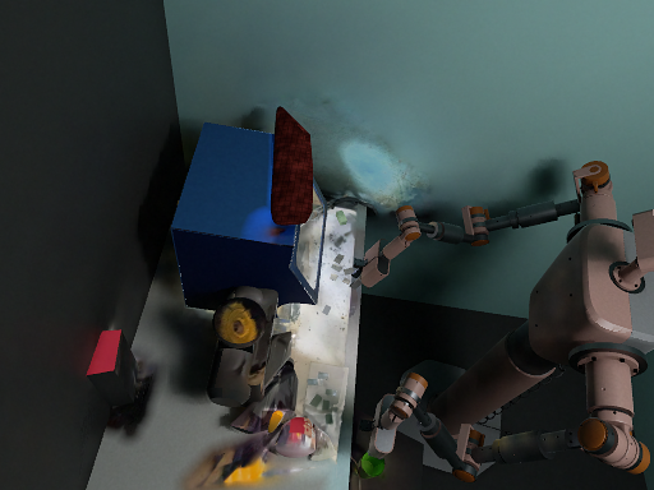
the buffing wheel seen at (x=234, y=319) depth value ... 1.34 meters
the spot at pixel (x=55, y=292)-to-spot at pixel (x=119, y=129) depth gap ... 0.20 meters
the spot at pixel (x=14, y=9)-the spot at pixel (x=380, y=380) closer to camera ... the spot at pixel (x=14, y=9)
distance camera to the dark red slab seen at (x=290, y=134) ... 1.48 meters
